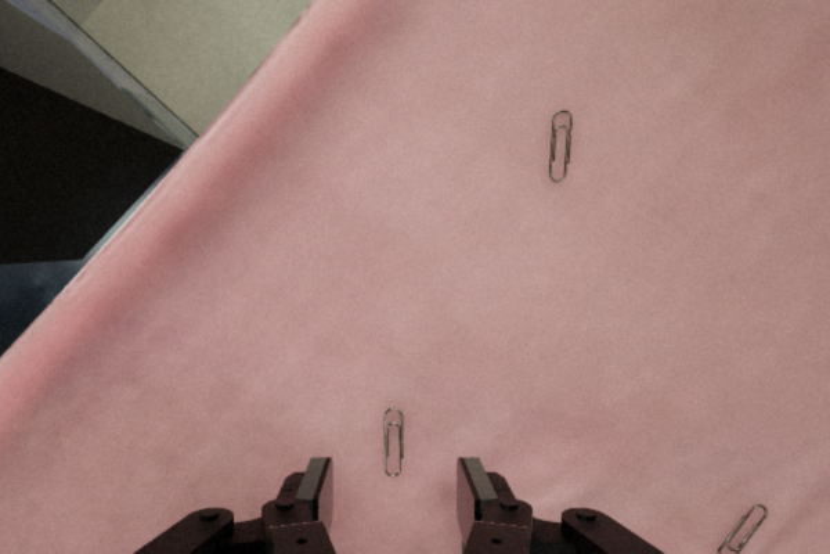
Question: Compute the distance between the fingertips and the spot at x=36, y=243. Use centimetres. Format: JSON
Answer: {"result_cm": 40.0}

Question: From the fingertips, how far forward (along the gripper axis) is the spot at x=144, y=182 (centimetres)? Format: JSON
Answer: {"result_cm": 36.5}

Question: For a straight-on approach to the spot at x=144, y=182, what lateral and vertical repositioning does the gripper need first (centimetres)? Format: JSON Positive means left and down.
Answer: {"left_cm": 22.0, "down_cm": -13.4}

